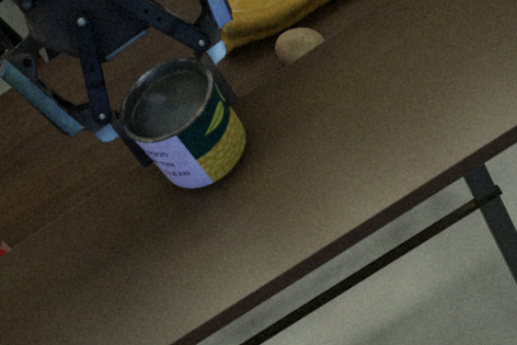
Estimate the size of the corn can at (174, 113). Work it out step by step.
True size ≈ 8.5 cm
Edges: (148, 69), (215, 181)
Apparent size = √((215 − 148)² + (181 − 69)²) = 131 px
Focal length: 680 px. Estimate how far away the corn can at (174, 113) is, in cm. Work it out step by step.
Depth = focal length × true size ÷ apparent size = 680 × 8.5 ÷ 131 = 44.1 cm
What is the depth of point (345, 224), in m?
0.403
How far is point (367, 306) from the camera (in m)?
1.303
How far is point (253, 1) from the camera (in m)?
0.705
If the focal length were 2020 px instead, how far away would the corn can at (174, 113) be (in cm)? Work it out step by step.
Depth = focal length × true size ÷ apparent size = 2020 × 8.5 ÷ 131 = 131.1 cm
